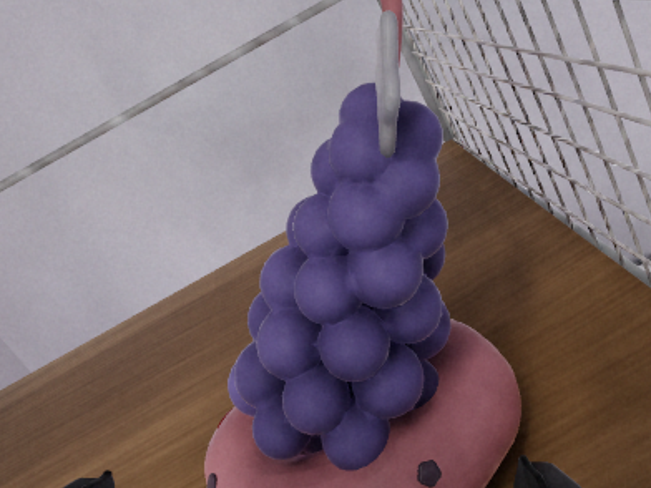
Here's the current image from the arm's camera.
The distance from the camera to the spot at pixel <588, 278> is 6.2 inches.
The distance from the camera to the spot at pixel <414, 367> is 4.5 inches.
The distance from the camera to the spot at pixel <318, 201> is 4.3 inches.
